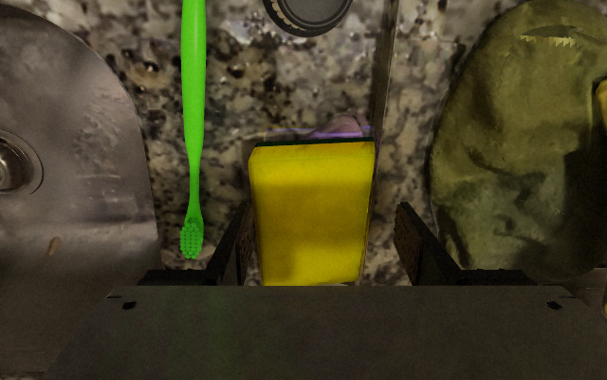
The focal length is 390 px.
[request] How far do the fingertips need to slide left or right to match up with the green toothbrush at (191, 9)?
[reply] 2.8 in left
[request] Give the straight-line distance between the yellow sponge at (291, 200) and the tool tip.
[reply] 1.1 in
[request] Quick one: is the sink drain strainer at (31, 187) leftward of the tool tip?
[reply] yes
[request] How much do the fingers need to go left or right to get in line with the point at (395, 255)?
[reply] 2.1 in right
